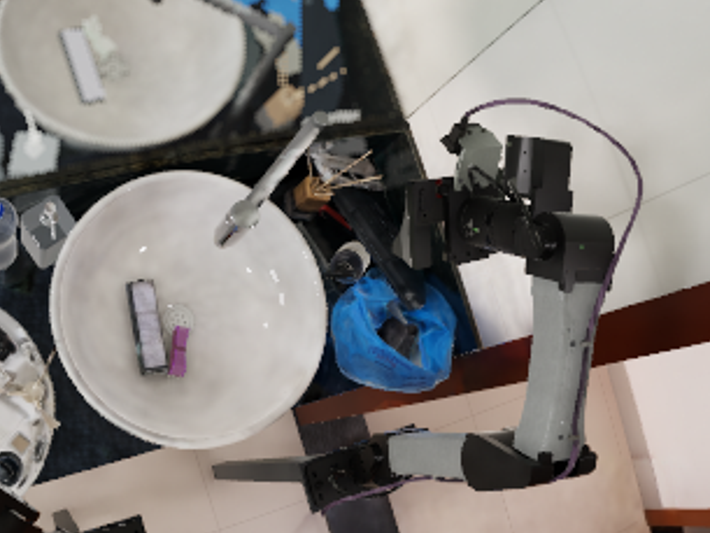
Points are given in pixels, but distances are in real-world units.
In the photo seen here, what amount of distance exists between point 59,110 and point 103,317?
37.6 cm

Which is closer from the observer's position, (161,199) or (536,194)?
(536,194)

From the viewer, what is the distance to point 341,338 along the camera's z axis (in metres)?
1.157

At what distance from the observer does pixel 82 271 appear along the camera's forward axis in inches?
41.24

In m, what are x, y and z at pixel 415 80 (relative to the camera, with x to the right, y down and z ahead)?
(0.095, -0.291, 1.112)

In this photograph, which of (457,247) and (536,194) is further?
(457,247)

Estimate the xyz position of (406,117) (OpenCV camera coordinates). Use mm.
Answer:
(91, -265, 1277)

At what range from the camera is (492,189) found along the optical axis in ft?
2.715

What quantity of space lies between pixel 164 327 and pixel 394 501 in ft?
4.034

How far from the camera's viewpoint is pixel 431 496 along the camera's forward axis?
7.131 ft

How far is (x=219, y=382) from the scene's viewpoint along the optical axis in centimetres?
113.2

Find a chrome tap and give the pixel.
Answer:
[273,175]

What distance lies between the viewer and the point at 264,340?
1173mm

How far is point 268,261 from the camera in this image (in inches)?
46.83

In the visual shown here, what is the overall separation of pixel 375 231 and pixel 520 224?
0.619 metres

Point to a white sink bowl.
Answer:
(233,340)

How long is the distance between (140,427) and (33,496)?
977mm

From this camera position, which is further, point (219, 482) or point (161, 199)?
point (219, 482)

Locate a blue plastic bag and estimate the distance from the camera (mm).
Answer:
(431,329), 1250 mm

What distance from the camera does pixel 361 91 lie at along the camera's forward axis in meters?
1.094
